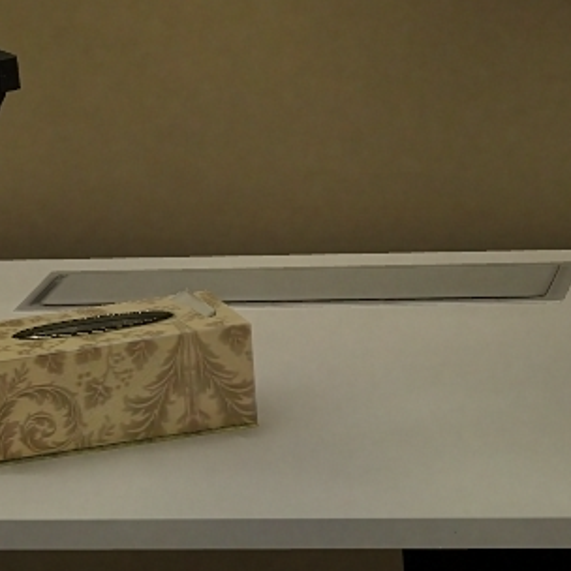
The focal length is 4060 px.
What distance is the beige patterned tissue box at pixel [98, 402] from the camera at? About 3.23 m from the camera.
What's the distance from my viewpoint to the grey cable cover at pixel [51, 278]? Roughly 3.79 m from the viewpoint.
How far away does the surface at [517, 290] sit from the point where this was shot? About 3.63 m.
